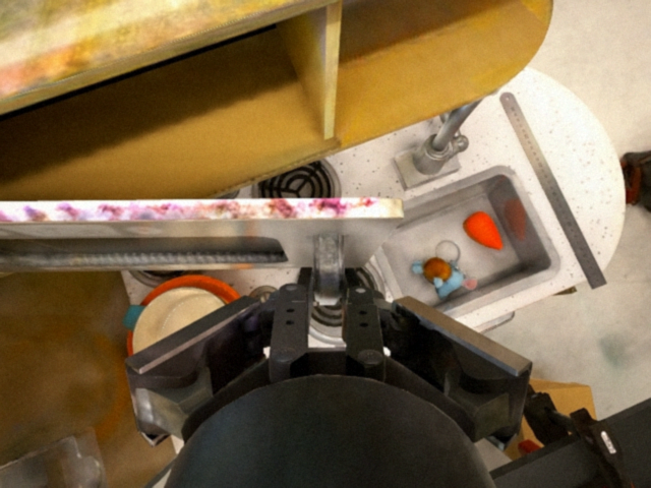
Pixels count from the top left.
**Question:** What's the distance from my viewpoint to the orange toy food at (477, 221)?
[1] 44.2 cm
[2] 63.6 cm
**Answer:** [2] 63.6 cm

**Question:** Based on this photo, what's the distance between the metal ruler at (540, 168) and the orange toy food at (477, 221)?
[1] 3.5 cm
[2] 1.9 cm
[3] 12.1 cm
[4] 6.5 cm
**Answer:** [3] 12.1 cm

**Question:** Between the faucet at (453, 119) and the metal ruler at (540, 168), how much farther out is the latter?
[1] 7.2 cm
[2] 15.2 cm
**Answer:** [2] 15.2 cm

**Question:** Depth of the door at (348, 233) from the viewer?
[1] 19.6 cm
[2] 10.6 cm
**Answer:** [1] 19.6 cm

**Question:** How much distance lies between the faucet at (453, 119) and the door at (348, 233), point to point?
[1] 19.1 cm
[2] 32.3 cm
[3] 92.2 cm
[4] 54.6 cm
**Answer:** [2] 32.3 cm

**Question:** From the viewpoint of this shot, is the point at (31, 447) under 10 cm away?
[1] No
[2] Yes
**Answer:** [1] No

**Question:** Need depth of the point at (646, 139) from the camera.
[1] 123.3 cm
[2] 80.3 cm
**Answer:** [1] 123.3 cm

